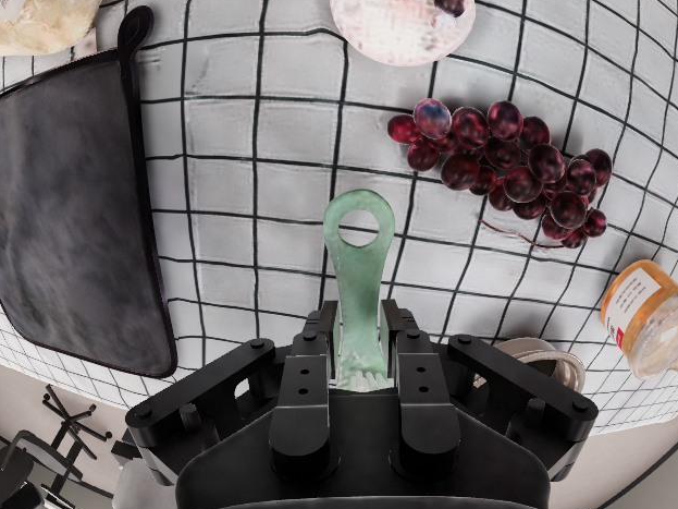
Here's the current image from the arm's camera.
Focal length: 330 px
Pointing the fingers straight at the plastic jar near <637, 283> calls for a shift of 228 mm to the right and 11 mm up.
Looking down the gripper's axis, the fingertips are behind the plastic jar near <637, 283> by 47 mm.
